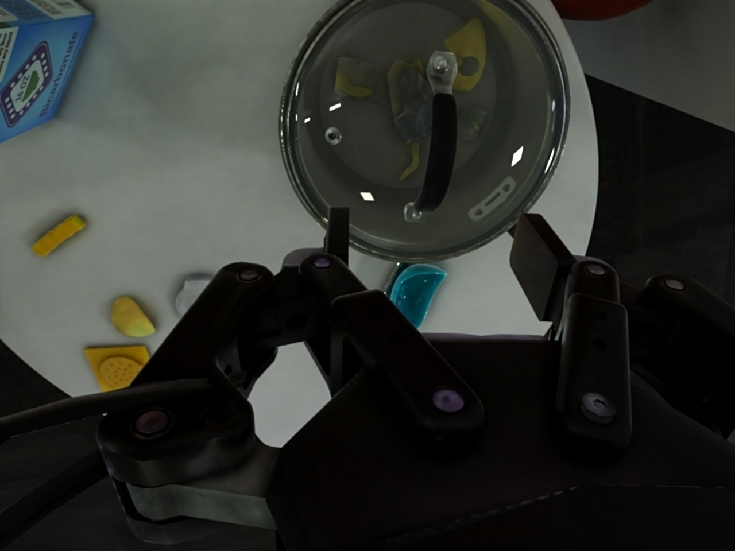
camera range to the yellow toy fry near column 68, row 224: 0.402 metres
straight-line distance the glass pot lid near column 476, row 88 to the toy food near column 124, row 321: 0.391 metres
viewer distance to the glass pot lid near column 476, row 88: 0.257 metres
